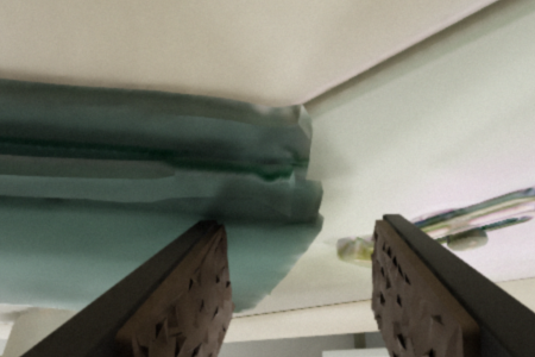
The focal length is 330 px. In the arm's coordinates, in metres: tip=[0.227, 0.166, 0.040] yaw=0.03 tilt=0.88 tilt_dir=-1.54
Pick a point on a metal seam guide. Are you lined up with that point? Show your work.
Metal seam guide: pixel (457, 217)
Spot straight below the gripper: (300, 228)
Offset right in the picture ≈ 0.047 m
Offset up in the picture ≈ -0.013 m, after correcting for the viewing angle (in raw pixels, the point is above the landing spot)
Picture right, in the arm's axes = (cos(yaw), sin(yaw)) = (cos(0.03), sin(0.03)) = (1.000, 0.030)
Picture up, in the arm's axes = (-sin(yaw), cos(yaw)) = (-0.030, 1.000)
Move = offset right * picture right + offset up * picture up = 0.047 * (1.000, 0.030) + (-0.013) * (-0.030, 1.000) = (0.047, -0.012) m
New position = tip + move = (0.227, 0.166) + (0.047, -0.012) = (0.274, 0.154) m
Distance to move = sqrt(0.047^2 + (-0.012)^2) = 0.049 m
Lined up (within 0.02 m)? 0.049 >= 0.02, so no
